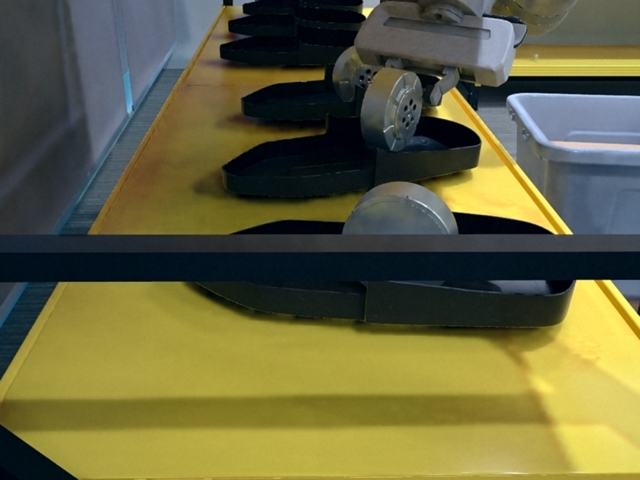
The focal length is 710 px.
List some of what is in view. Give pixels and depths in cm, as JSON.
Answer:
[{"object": "black shallow casing", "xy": [273, 49], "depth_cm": 146.3}, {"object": "motor", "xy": [390, 100], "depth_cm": 80.1}]

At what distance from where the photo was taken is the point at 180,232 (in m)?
0.72

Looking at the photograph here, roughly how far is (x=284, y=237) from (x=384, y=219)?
9.91 inches

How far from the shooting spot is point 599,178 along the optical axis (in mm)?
1344

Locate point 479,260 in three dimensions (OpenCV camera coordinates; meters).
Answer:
(0.071, 0.009, 0.314)

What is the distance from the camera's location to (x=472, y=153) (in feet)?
2.75

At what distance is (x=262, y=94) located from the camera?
1098 millimetres

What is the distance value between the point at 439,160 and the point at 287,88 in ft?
1.29

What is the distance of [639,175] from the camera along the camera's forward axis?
1.34 metres

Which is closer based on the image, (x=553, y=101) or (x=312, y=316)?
(x=312, y=316)

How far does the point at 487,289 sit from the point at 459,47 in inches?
14.13

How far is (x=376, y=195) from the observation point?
0.57 m

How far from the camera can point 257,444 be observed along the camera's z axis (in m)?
0.45

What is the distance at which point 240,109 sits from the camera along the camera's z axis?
111.5 cm

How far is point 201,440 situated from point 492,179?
0.54m

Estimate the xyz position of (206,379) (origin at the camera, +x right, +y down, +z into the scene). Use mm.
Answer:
(-81, 99, 505)

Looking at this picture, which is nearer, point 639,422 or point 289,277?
point 289,277

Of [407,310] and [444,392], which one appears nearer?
[444,392]
